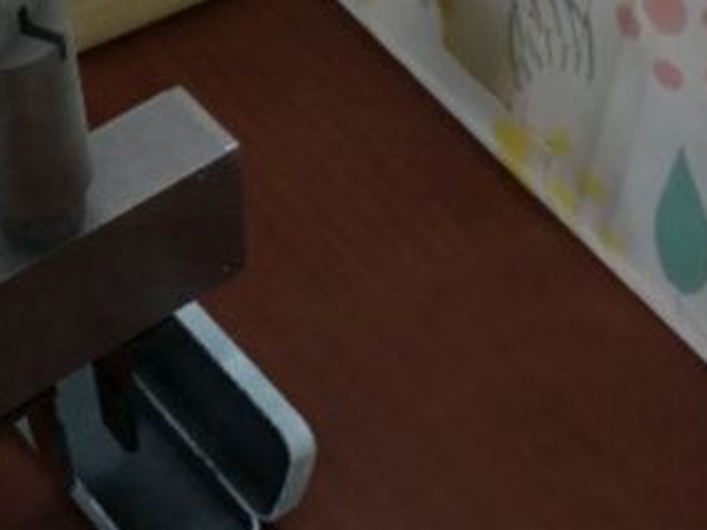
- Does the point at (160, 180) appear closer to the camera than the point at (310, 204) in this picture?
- yes
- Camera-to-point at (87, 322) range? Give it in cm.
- ~76.2 centimeters
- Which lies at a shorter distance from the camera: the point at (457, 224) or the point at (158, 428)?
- the point at (158, 428)
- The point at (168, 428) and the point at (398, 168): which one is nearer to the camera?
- the point at (168, 428)
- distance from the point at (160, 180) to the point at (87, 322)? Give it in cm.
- ~7.1 centimeters
